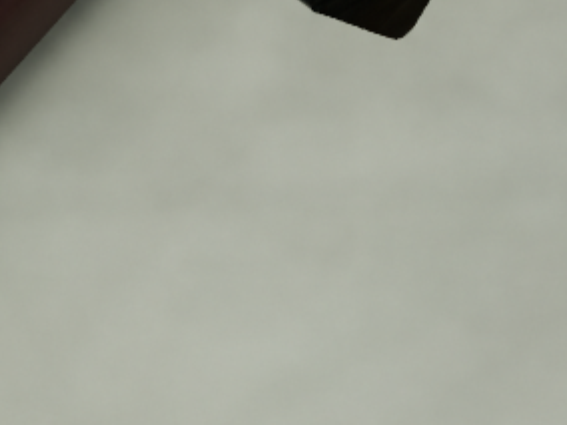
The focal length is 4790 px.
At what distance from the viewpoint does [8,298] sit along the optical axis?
542mm

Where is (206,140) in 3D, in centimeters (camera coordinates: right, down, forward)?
(-0.9, -0.8, 55.8)

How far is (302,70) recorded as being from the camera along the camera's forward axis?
56.6 centimetres

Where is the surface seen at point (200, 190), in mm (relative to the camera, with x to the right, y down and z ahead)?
(-10, -3, 553)

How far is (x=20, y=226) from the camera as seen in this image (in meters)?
0.549

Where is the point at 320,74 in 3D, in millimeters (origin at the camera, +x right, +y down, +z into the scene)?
(4, -16, 566)

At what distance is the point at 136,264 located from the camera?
1.790ft

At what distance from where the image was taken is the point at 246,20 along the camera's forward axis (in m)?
0.571

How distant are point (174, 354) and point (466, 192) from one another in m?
0.042

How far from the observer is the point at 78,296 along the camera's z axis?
54.2 centimetres

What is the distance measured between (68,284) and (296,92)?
0.130ft

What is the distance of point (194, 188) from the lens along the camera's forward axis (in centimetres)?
55.3

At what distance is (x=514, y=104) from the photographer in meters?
0.564

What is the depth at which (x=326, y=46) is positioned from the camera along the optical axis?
569mm

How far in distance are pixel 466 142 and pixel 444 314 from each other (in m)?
0.026

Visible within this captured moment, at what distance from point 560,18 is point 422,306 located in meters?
0.049
